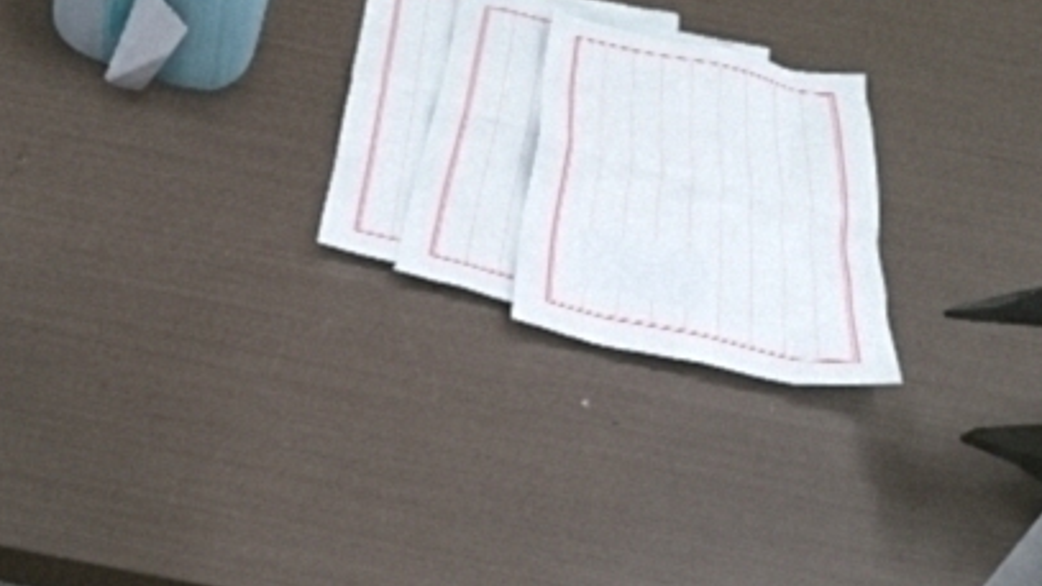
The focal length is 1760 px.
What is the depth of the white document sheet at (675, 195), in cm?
89.0
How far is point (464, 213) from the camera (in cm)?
85.8
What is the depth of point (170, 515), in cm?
71.0
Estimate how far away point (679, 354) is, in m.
0.80
